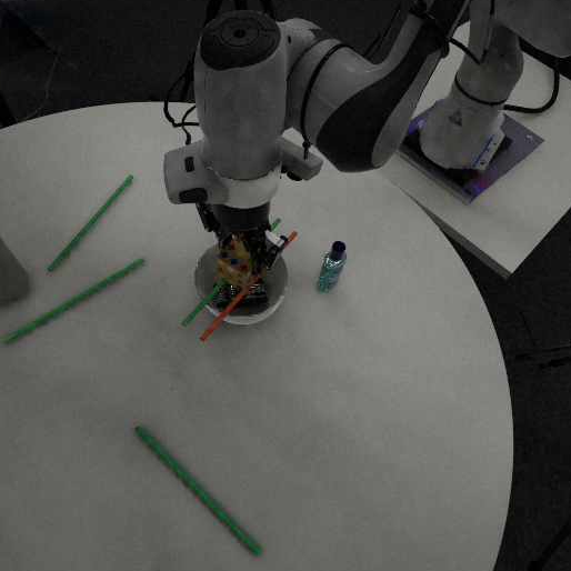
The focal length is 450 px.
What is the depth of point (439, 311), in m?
0.834
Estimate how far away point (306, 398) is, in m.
0.720
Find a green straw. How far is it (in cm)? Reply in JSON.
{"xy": [190, 480], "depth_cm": 63.3}
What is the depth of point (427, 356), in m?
0.785
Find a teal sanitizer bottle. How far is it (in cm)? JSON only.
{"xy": [330, 268], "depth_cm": 75.1}
